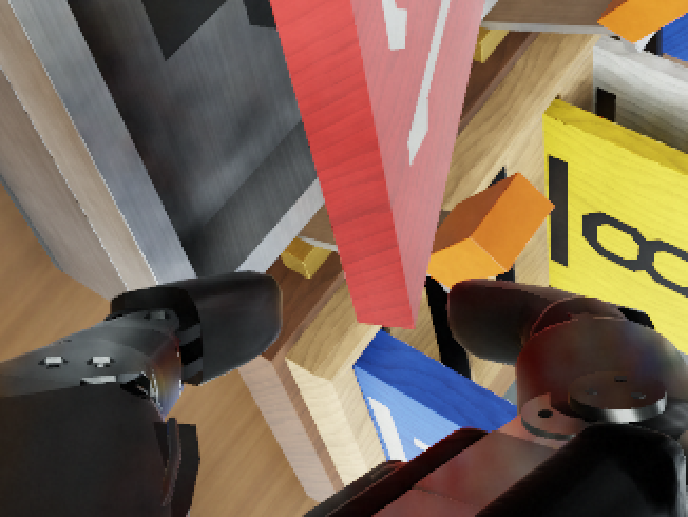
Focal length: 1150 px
**Question:** What is the depth value of the spot at pixel (x=518, y=226)? Round it.
**Answer:** From where the picture was taken, the spot at pixel (x=518, y=226) is about 11 inches away.

**Question:** What is the depth value of the spot at pixel (x=296, y=319)? Round it.
**Answer:** From where the picture was taken, the spot at pixel (x=296, y=319) is about 13 inches away.

**Question:** What is the depth value of the spot at pixel (x=361, y=176)? Round it.
**Answer:** From where the picture was taken, the spot at pixel (x=361, y=176) is about 8 inches away.

**Question:** What is the depth value of the spot at pixel (x=127, y=340)? Round it.
**Answer:** From where the picture was taken, the spot at pixel (x=127, y=340) is about 7 inches away.

